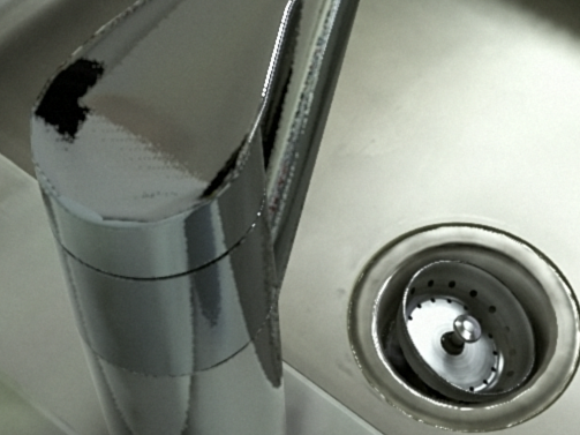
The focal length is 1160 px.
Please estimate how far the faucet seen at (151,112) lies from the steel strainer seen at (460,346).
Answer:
15.7 inches
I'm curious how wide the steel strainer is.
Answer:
3.1 inches
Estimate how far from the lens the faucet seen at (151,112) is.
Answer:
10.1 inches
